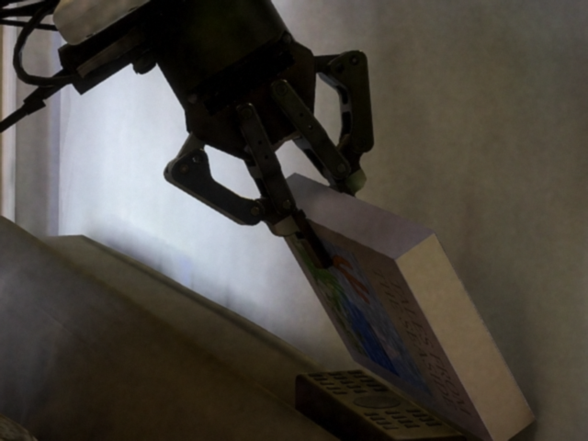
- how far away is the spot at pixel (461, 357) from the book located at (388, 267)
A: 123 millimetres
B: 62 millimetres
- B: 62 millimetres
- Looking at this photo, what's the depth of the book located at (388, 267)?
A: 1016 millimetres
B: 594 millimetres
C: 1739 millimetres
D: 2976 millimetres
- A: 1016 millimetres
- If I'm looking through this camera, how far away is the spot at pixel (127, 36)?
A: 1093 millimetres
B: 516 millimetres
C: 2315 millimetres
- A: 1093 millimetres
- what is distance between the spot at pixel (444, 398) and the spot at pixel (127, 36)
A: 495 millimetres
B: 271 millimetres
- B: 271 millimetres
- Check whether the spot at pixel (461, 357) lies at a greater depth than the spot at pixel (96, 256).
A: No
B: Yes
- A: No
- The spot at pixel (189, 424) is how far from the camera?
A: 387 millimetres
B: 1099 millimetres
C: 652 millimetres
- B: 1099 millimetres
